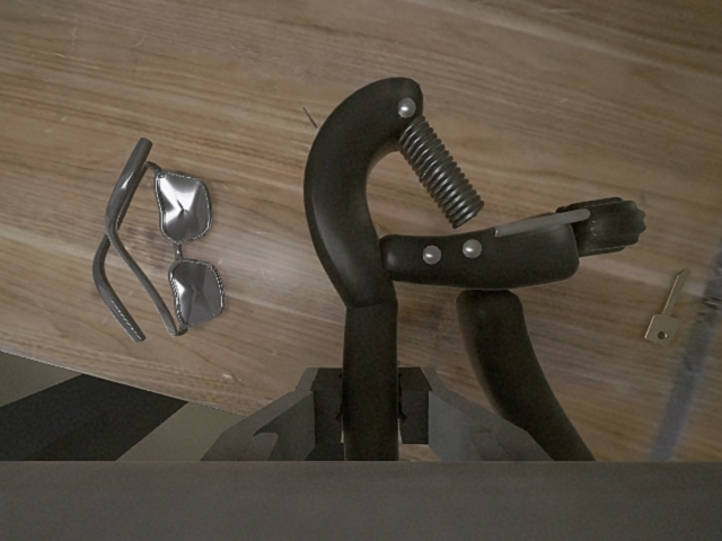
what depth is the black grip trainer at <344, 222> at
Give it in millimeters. The camera is 64 millimeters from the black grip trainer at <344, 222>.
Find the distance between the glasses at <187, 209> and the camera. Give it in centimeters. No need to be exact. Maybe 19 centimeters.
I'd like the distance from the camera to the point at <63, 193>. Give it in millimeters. It's 192 millimeters away.
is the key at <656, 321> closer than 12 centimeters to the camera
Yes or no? No.
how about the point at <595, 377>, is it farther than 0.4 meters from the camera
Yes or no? No.
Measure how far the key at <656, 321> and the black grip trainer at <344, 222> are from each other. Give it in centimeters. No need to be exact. Just about 29 centimeters.
